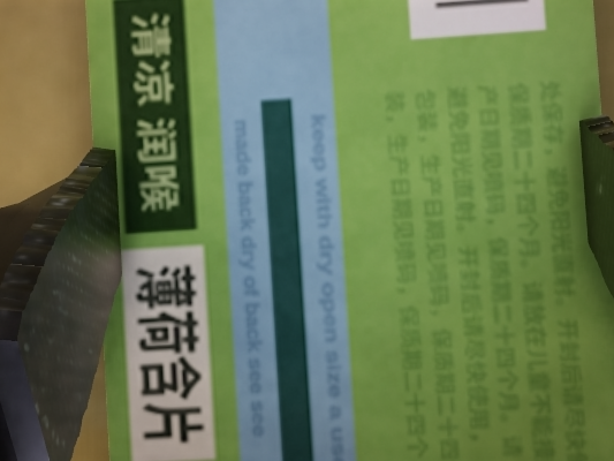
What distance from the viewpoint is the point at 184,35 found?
12.2 centimetres

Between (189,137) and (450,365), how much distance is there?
47 mm

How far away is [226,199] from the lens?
12.1 cm

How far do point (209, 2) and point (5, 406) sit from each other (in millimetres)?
63

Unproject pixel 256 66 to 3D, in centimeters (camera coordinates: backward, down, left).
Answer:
(-12.1, -2.2, 0.7)

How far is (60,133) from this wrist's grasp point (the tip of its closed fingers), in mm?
54

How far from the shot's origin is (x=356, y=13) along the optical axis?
0.121m

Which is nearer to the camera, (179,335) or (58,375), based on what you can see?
(58,375)

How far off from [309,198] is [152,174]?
0.022 m

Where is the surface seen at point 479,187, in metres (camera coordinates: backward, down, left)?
(-0.119, -0.006, -0.023)

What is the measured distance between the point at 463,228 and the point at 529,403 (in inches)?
0.97

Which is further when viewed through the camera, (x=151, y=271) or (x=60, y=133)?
(x=60, y=133)

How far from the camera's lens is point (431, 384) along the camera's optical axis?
119 mm

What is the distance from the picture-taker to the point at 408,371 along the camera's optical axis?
0.119 m

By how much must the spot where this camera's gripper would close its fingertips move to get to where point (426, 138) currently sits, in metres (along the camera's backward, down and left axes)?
(0.019, 0.000, -0.011)

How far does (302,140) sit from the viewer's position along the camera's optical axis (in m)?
0.120

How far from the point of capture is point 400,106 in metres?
0.120

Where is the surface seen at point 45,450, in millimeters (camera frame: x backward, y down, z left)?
(-86, 21, 25)

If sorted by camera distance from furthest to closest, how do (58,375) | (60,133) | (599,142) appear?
(60,133) → (599,142) → (58,375)

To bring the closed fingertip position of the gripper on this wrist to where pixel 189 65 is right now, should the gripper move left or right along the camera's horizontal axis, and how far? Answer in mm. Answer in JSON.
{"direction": "left", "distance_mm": 22}

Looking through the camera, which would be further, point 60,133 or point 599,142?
point 60,133

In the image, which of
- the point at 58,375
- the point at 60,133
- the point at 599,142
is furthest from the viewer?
the point at 60,133

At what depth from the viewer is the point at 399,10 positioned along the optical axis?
4.75 inches

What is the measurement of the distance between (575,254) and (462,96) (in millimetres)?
26

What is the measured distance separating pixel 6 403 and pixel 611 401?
3.03 inches

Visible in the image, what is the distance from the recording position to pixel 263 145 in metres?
0.121

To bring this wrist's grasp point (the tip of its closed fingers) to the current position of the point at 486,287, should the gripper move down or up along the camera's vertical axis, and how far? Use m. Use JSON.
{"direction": "down", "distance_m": 0.020}
